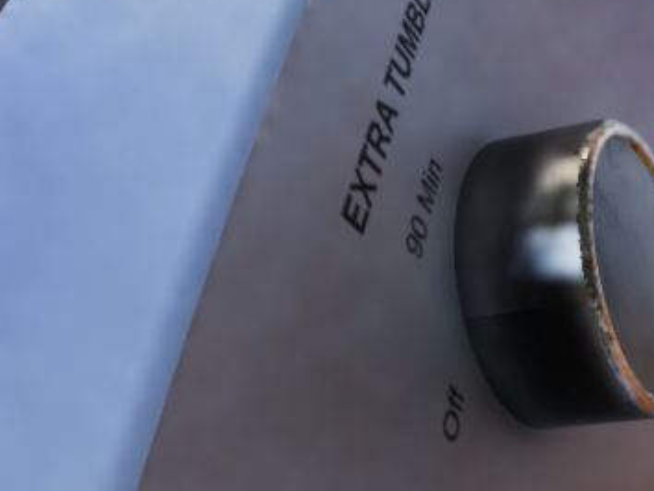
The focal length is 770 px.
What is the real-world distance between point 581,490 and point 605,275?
4.7 centimetres

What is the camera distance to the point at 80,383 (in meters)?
0.073

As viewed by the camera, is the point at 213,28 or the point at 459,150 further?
the point at 459,150

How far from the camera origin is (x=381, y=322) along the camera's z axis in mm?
97

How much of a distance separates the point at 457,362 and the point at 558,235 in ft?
0.076

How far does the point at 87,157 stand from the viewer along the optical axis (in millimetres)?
88

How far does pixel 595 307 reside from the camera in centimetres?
10.0

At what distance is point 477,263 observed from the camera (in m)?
0.110

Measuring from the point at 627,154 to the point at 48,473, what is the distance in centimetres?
9.6

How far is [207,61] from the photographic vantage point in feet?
0.301

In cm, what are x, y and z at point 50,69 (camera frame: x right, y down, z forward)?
(-3.5, -2.2, 10.0)

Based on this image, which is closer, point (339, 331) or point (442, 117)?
point (339, 331)

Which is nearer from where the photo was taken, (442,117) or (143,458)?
(143,458)

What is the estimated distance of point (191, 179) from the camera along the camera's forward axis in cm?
8.2

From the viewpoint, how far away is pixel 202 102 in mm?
88

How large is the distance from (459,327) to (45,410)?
0.059 metres

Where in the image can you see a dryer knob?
(606, 242)

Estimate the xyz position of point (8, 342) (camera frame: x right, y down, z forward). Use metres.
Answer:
(-0.030, 0.009, 0.078)
